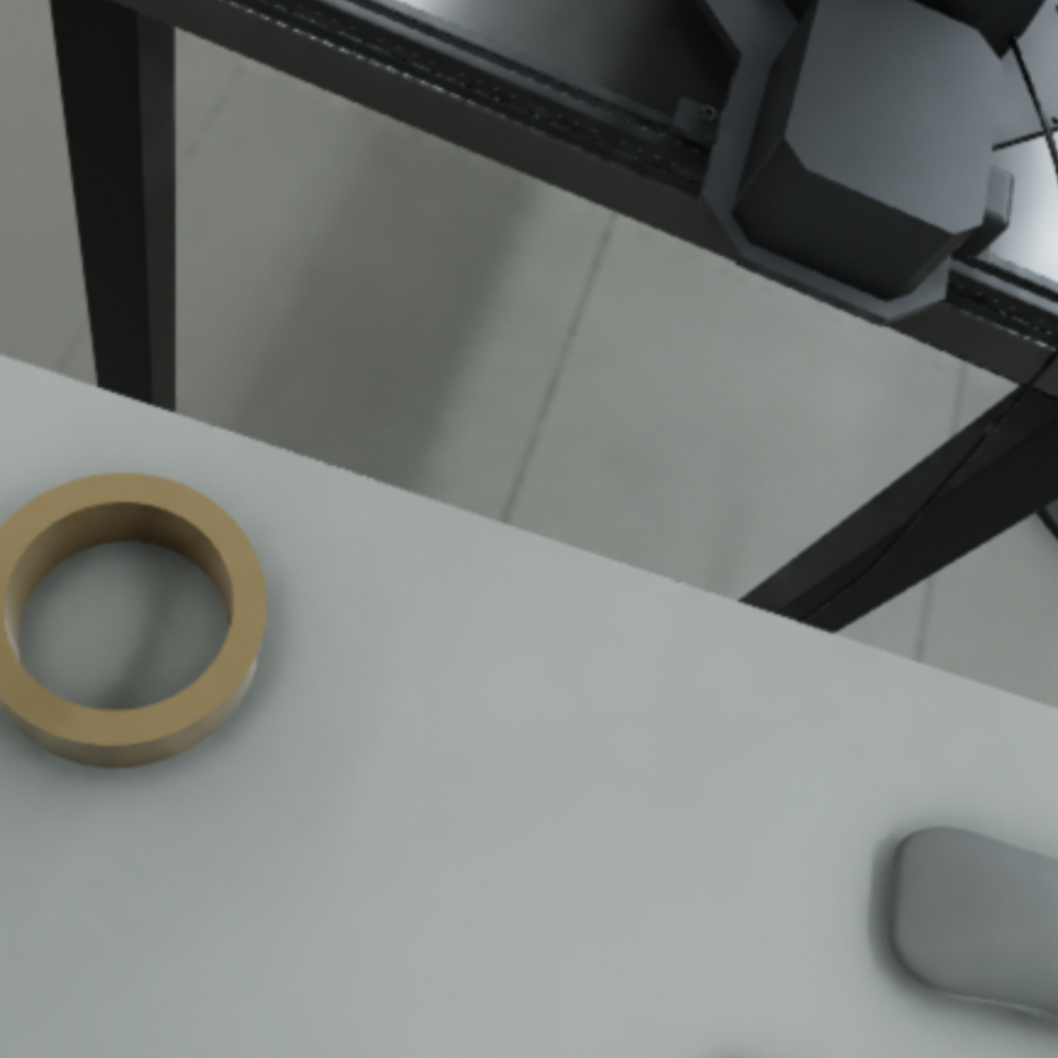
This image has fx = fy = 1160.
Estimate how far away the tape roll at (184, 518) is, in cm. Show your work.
Physical size ≈ 9.8 cm
Opposite edges: (115, 473), (115, 767)
Size in pixels = 767 − 473 = 294 px
Distance from the camera = focal length × physical size ÷ size in pixels = 1160 × 9.8 ÷ 294 = 38.7 cm
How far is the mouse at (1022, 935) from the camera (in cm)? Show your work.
Physical size ≈ 5.7 cm
Opposite edges: (1003, 1004), (1045, 853)
Size in pixels = √((1045 − 1003)² + (1004 − 853)²) = 157 px
Distance from the camera = focal length × physical size ÷ size in pixels = 1160 × 5.7 ÷ 157 = 42.1 cm
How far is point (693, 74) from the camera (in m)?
0.563
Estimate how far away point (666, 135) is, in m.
0.522
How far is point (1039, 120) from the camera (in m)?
0.518
